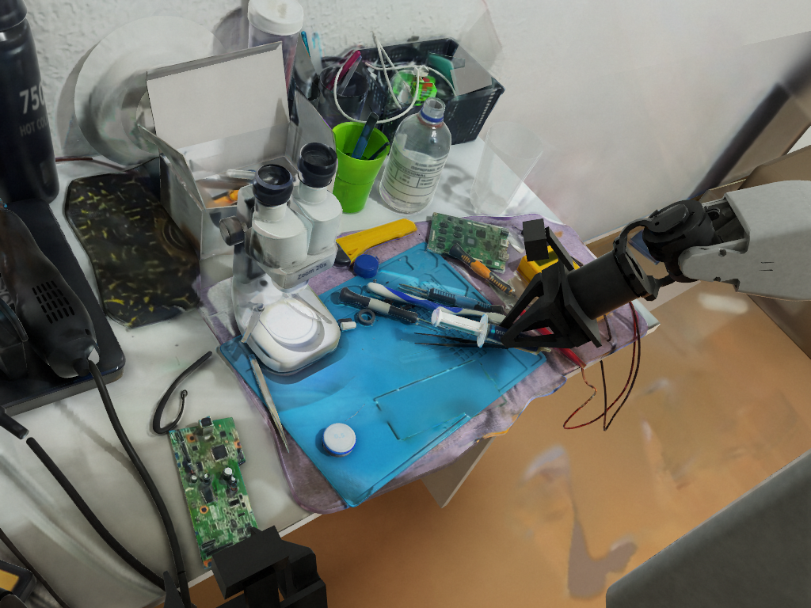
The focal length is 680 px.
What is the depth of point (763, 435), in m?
1.931
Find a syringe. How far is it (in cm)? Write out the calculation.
Position in the image: (494, 334)
Edges: (435, 308), (500, 338)
Span in the image = √((500 - 435)² + (338 - 308)²) = 72 px
Actual span ≈ 8.1 cm
Depth = focal length · actual span / span in the image = 680 · 8.1 / 72 = 76.5 cm
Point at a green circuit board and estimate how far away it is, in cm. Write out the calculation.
Position in the image: (222, 526)
Edges: (185, 498), (243, 483)
Span in the image = √((243 - 185)² + (498 - 483)²) = 60 px
Actual span ≈ 5.5 cm
Depth = focal length · actual span / span in the image = 680 · 5.5 / 60 = 62.3 cm
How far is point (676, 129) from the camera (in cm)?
194.4
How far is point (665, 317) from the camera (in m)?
2.141
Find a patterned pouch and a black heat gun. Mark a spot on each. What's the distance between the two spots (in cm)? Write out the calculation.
Patterned pouch: pixel (131, 267), depth ≈ 78.0 cm
Black heat gun: pixel (68, 325), depth ≈ 62.8 cm
Difference across the image ≈ 6.2 cm
Depth difference = 78.0 - 62.8 = 15.2 cm
Distance = √(difference across the image² + depth difference²) = √(6.2² + 15.2²) = 16.4 cm
